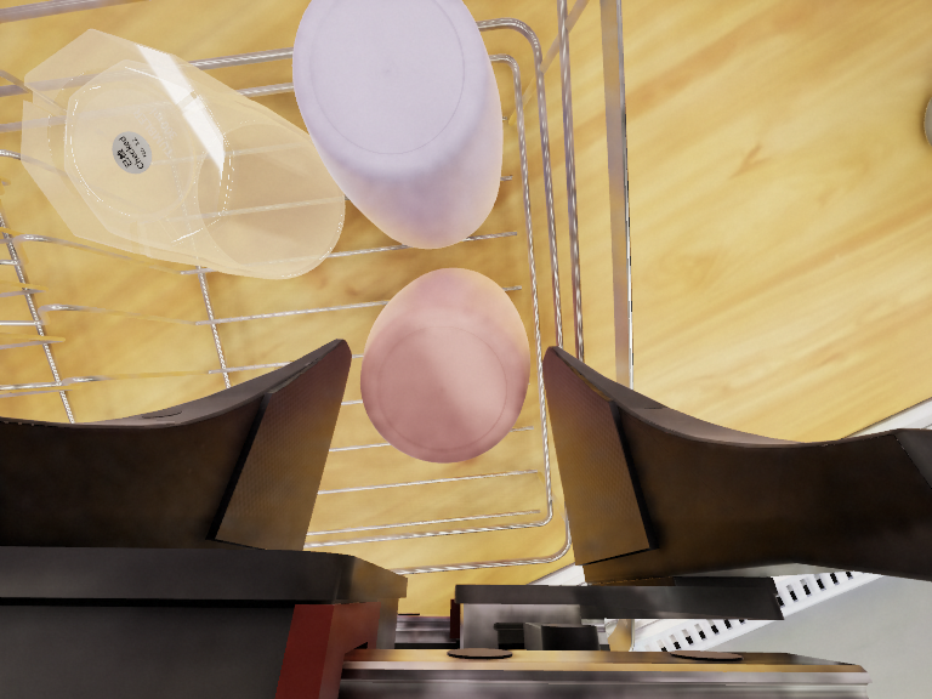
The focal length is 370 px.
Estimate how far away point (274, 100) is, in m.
0.223
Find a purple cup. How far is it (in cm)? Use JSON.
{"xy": [405, 81], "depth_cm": 10.0}
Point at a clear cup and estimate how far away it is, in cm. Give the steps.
Pixel: (102, 132)
Edge pixels: (150, 256), (208, 74)
Apparent size = √((208 − 150)² + (256 − 74)²) = 191 px
True size ≈ 6.3 cm
Distance from the camera = focal length × true size ÷ apparent size = 370 × 6.3 ÷ 191 = 12.2 cm
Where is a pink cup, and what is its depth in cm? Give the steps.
Pixel: (470, 348)
Edge pixels: (361, 365), (530, 365)
Apparent size = 530 − 361 = 169 px
True size ≈ 5.4 cm
Distance from the camera = focal length × true size ÷ apparent size = 370 × 5.4 ÷ 169 = 11.8 cm
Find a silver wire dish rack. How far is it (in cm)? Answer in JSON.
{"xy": [564, 20], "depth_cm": 14.2}
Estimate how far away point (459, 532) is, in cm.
25.1
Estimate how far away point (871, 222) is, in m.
0.233
